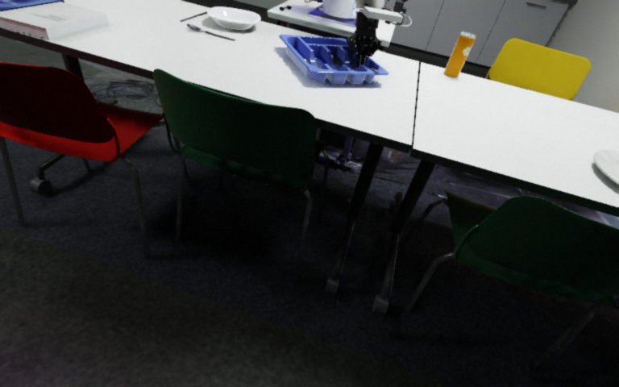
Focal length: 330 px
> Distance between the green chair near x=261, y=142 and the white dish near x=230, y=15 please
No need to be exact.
about 82 centimetres
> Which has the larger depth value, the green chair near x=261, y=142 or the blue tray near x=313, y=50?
the blue tray
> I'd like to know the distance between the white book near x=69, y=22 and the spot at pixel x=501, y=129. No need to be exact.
about 135 centimetres
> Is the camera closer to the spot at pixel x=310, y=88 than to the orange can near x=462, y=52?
yep
